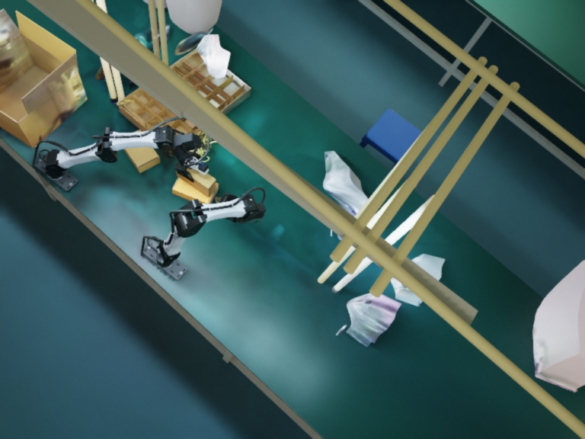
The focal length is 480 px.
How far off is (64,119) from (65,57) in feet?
0.944

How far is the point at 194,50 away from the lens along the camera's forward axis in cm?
244.2

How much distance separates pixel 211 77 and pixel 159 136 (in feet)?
2.263

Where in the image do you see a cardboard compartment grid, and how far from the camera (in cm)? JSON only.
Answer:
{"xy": [235, 94], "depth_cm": 241.7}

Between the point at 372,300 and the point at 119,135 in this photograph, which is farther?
the point at 372,300

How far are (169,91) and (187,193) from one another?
0.956m

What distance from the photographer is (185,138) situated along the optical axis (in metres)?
1.913

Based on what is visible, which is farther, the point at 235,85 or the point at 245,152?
the point at 235,85

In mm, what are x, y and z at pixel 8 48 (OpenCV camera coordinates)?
(-1234, -744, 2108)

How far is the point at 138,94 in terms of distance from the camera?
233.0 cm

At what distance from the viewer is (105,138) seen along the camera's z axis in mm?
1944

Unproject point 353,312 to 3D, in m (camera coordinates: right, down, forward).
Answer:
(0.255, 0.385, 2.015)

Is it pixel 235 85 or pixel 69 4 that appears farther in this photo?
pixel 235 85

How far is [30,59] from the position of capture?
2.262 metres

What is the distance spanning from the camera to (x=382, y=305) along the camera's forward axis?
6.620ft

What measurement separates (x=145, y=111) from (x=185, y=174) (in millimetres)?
515

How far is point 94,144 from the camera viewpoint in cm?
195.3

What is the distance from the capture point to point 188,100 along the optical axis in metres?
1.229
